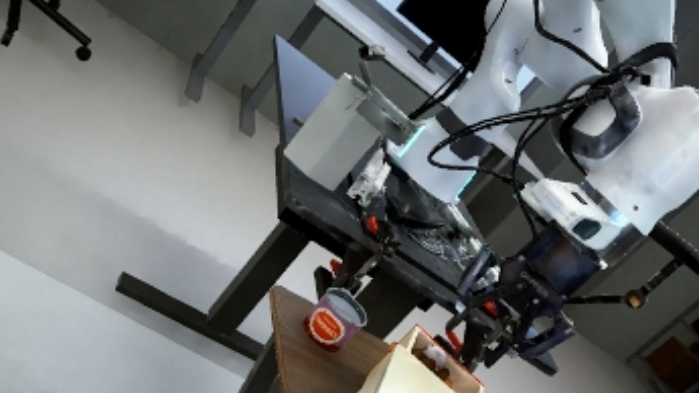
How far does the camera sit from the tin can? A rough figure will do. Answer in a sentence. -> The depth is 33 in.
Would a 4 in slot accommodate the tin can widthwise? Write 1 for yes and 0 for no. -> 1
